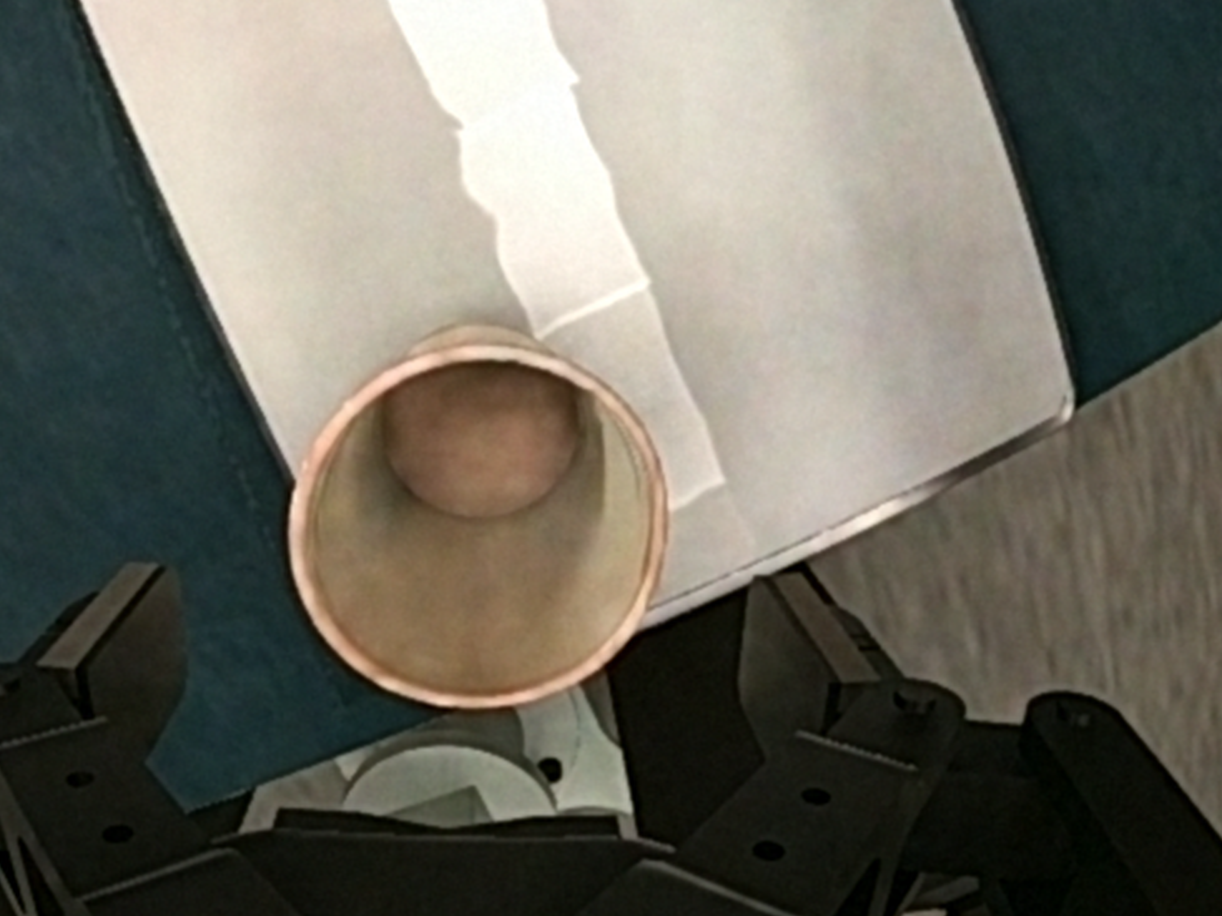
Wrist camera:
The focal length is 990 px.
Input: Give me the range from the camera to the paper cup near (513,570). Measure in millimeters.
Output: 237 mm
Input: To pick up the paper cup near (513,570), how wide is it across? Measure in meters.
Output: 0.075 m
